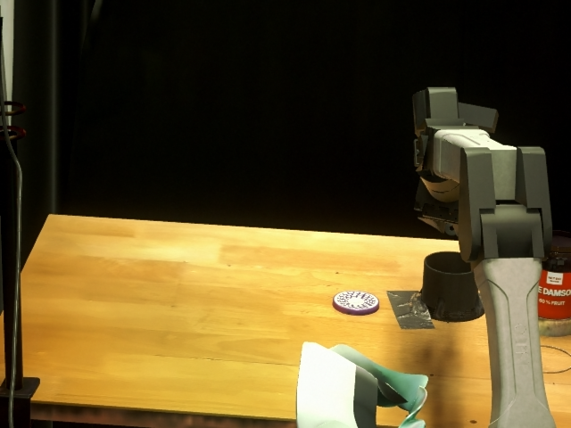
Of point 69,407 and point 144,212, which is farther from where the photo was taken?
point 144,212

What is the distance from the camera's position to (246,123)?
303.9 cm

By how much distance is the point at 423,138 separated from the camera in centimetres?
223.1

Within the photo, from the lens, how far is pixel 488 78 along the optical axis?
302.3cm

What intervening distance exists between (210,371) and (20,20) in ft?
4.090

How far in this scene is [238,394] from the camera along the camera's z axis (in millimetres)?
2331

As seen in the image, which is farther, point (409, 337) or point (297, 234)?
point (297, 234)

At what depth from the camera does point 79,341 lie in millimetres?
2445

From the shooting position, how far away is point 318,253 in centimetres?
275.0

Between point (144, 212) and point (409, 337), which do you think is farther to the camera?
point (144, 212)

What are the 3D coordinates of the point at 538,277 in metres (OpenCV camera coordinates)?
(0.272, 0.069, 1.981)

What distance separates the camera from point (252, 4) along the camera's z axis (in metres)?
2.946

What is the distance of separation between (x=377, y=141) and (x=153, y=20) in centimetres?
41.5

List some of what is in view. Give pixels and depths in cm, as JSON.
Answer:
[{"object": "black cup holder", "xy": [457, 298], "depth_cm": 255.5}]

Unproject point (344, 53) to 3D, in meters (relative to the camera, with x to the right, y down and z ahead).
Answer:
(0.096, -0.260, 2.967)

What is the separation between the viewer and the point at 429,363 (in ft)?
7.989

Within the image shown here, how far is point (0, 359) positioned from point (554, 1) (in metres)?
1.108

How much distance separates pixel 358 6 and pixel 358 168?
11.02 inches
